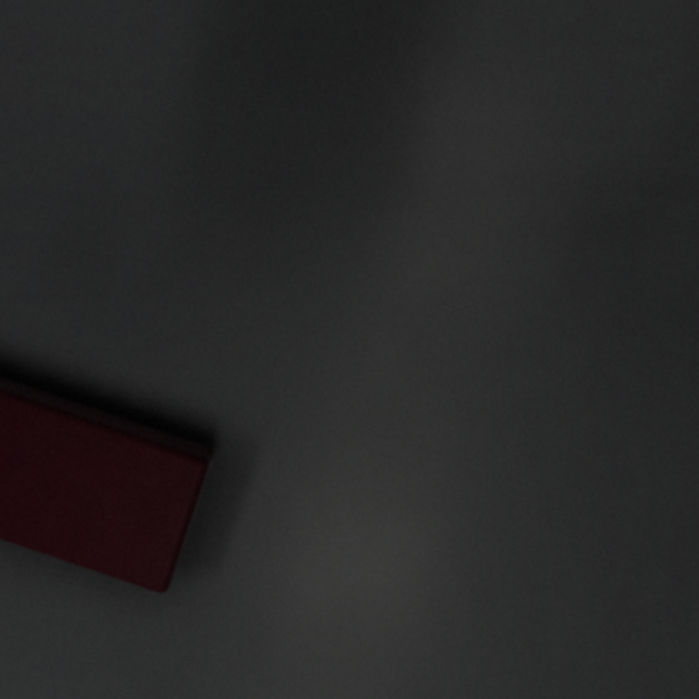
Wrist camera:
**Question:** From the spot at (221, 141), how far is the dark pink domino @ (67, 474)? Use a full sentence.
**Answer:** A string stretched from the spot at (221, 141) to the dark pink domino @ (67, 474) would measure 4.8 cm.

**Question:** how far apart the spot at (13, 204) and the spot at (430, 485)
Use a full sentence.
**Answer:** Between the spot at (13, 204) and the spot at (430, 485), the distance is 6.8 cm.

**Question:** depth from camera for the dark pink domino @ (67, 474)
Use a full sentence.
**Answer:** The camera sees the dark pink domino @ (67, 474) at a depth of 13.7 cm.

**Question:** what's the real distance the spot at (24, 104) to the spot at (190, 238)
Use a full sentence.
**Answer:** Between the spot at (24, 104) and the spot at (190, 238), the distance is 2.8 cm.

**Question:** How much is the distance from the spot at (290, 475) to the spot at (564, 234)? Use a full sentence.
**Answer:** Measured in 3D, the distance from the spot at (290, 475) to the spot at (564, 234) is 4.9 cm.

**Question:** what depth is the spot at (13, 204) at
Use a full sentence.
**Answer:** As far as I can tell, the spot at (13, 204) is 13.9 cm from the camera.

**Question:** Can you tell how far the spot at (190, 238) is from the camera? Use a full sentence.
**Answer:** The distance from the camera to the spot at (190, 238) is 13.9 cm.

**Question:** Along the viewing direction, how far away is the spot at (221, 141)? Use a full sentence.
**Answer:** The spot at (221, 141) has a depth from the camera of 13.7 cm.

